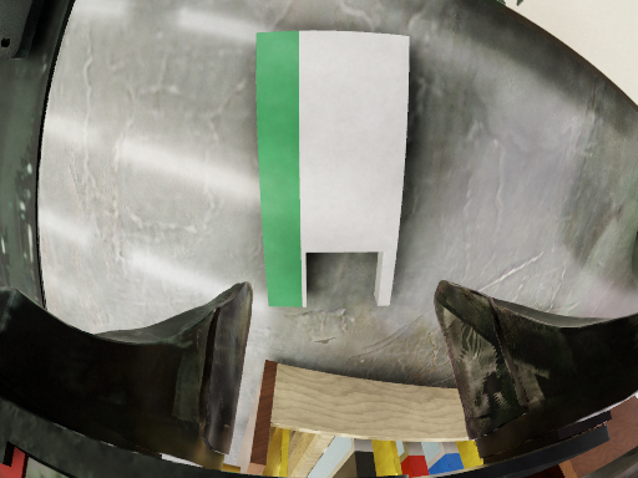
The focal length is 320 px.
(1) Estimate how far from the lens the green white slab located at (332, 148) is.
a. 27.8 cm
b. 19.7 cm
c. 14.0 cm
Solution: c. 14.0 cm
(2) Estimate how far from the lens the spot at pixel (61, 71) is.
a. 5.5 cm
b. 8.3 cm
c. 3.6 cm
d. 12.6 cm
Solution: d. 12.6 cm
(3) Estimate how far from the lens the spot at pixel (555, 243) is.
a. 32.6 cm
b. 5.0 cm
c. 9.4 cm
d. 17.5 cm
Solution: d. 17.5 cm
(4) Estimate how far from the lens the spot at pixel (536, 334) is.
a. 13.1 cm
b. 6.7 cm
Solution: b. 6.7 cm
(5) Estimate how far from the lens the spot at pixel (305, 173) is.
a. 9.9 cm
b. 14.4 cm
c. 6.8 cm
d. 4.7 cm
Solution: b. 14.4 cm
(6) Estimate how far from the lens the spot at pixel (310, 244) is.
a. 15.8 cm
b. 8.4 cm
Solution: a. 15.8 cm
